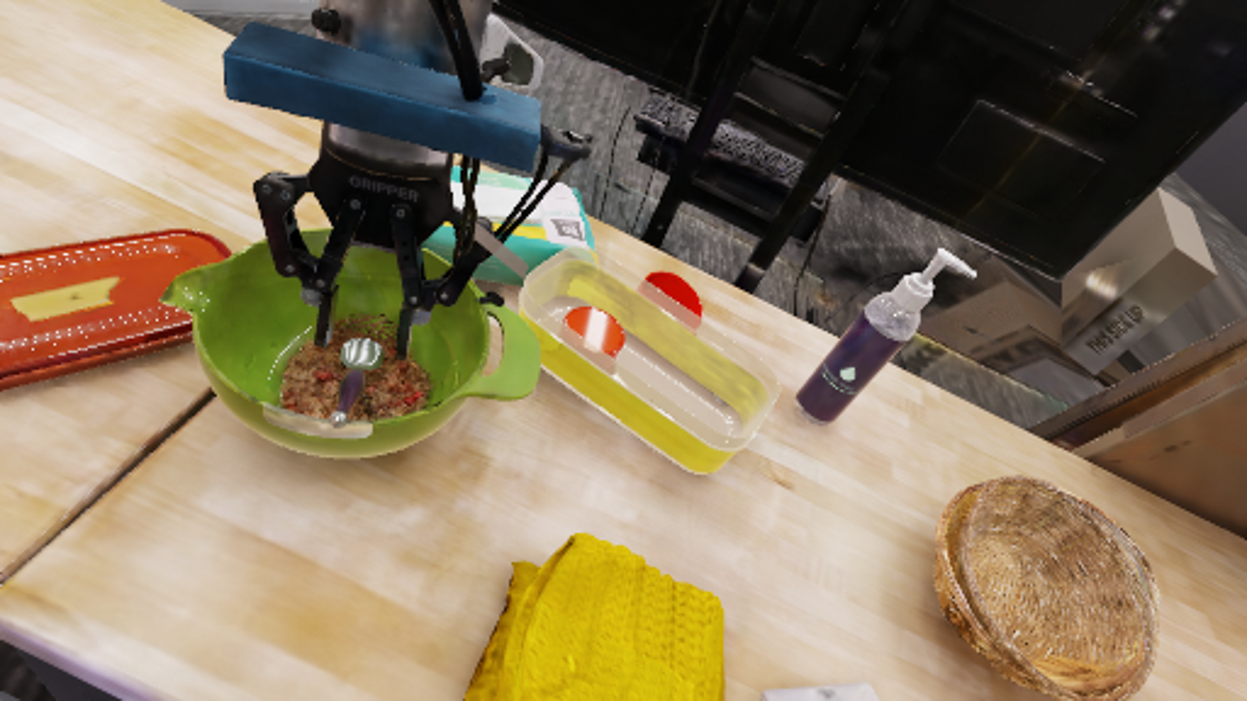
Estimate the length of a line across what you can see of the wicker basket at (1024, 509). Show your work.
Real span ~ 17.8 cm
Opposite edges: (957, 545), (1158, 646)
Apparent span = sqrt((1158 - 957)**2 + (646 - 545)**2) = 225 px
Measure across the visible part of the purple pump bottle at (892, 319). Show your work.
Real span ~ 20.6 cm
Opposite edges: (801, 413), (954, 257)
Apparent span = sqrt((954 - 801)**2 + (413 - 257)**2) = 219 px
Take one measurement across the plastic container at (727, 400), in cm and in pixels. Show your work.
Real span ~ 12.8 cm
Opposite edges: (601, 413), (678, 302)
Apparent span = sqrt((678 - 601)**2 + (413 - 302)**2) = 135 px
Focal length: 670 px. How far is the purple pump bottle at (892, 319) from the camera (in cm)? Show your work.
Distance from the camera = focal length * real span / apparent span = 670 * 20.6 / 219 = 63.0 cm
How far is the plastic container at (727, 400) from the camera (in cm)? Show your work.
Distance from the camera = focal length * real span / apparent span = 670 * 12.8 / 135 = 63.5 cm
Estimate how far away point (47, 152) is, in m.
0.579
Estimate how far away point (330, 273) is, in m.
0.408
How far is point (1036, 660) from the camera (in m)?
0.539
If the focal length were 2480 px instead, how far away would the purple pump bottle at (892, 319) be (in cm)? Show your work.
Distance from the camera = focal length * real span / apparent span = 2480 * 20.6 / 219 = 233.3 cm
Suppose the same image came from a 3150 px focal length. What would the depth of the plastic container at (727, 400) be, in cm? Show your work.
Distance from the camera = focal length * real span / apparent span = 3150 * 12.8 / 135 = 298.7 cm
